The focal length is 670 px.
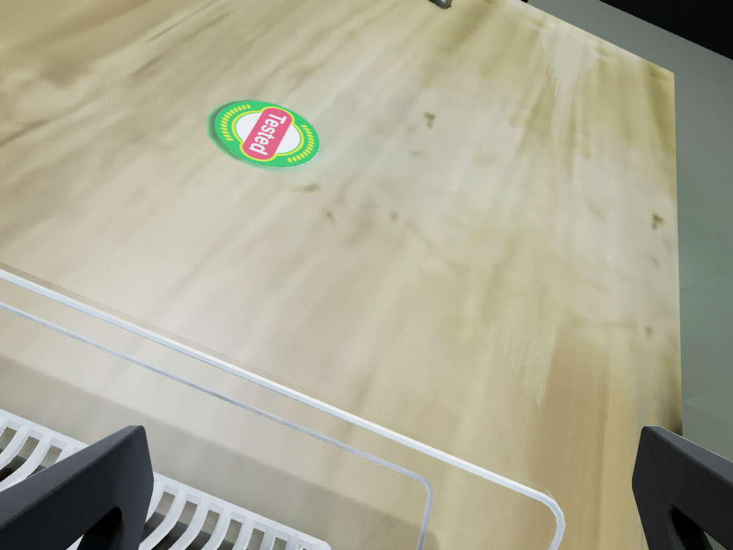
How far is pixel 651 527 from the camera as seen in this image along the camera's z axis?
11.5cm

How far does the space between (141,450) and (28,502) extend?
3.5 centimetres

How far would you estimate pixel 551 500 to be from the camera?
0.127 meters

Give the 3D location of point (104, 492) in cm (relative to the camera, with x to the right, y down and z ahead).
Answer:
(-4.0, 3.3, 10.4)

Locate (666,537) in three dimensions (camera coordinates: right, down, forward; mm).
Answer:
(49, 43, 109)

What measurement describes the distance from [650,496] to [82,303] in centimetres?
10.8

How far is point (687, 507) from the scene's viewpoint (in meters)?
0.102

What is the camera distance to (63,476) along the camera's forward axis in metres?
0.095

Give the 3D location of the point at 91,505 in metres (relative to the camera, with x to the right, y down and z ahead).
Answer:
(-0.041, 0.034, 0.100)

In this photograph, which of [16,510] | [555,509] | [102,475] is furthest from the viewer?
[555,509]

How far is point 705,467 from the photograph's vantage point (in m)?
0.097

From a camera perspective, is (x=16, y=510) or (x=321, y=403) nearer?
(x=16, y=510)

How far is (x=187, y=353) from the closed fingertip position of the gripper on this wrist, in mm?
42

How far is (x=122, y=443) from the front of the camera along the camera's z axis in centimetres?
11.1

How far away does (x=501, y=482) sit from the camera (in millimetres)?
126

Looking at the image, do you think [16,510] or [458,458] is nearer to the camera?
[16,510]

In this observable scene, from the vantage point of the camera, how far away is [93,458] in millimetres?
102

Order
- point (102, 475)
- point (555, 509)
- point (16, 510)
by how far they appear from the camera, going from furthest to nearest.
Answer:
point (555, 509), point (102, 475), point (16, 510)

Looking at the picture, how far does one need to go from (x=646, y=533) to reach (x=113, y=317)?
0.341 feet

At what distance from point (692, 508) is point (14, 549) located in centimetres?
9.3

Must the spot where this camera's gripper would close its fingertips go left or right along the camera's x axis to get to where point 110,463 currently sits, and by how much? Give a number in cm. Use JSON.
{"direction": "left", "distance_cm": 4.5}

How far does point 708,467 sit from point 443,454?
0.047 m

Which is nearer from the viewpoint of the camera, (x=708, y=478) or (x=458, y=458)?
(x=708, y=478)

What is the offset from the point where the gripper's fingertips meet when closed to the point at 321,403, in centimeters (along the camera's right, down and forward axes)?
(-1.3, -0.9, 0.3)

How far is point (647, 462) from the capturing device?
0.384 ft
